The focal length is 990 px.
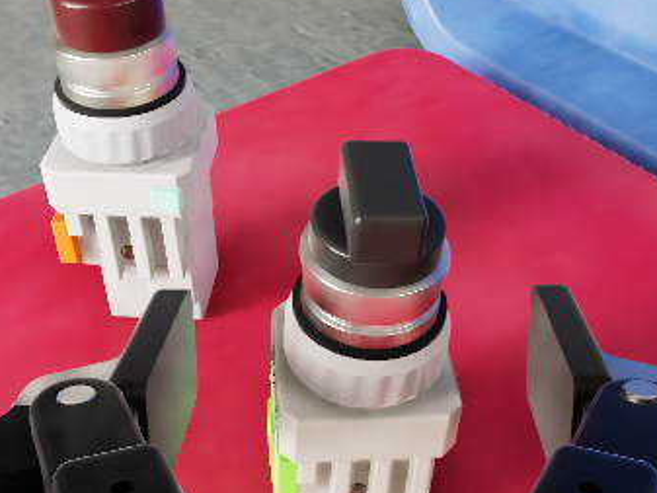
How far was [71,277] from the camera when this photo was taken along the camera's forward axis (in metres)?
0.24

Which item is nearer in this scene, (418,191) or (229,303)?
(418,191)

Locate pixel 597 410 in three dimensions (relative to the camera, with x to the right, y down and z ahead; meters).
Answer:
(0.034, 0.021, 0.125)

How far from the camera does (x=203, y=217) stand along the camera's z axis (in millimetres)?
225

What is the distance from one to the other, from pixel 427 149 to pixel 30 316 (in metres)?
0.12

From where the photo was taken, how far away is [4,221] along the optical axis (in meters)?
0.26

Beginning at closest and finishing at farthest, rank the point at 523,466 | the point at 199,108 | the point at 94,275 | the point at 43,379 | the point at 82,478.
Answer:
1. the point at 82,478
2. the point at 43,379
3. the point at 523,466
4. the point at 199,108
5. the point at 94,275

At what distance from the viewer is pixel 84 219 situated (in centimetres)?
21.0

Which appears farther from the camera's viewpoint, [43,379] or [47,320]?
[47,320]

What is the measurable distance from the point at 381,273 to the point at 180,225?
73mm

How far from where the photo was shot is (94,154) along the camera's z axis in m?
0.20

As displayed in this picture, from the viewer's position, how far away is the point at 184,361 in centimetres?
16.7

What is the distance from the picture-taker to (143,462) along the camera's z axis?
0.356ft

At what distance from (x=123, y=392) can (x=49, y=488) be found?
0.03 metres

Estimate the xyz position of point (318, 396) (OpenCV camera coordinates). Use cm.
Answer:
(-0.2, 2.5, 16.7)

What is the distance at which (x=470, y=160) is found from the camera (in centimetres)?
27.8

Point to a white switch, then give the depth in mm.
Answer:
(357, 382), 160 mm
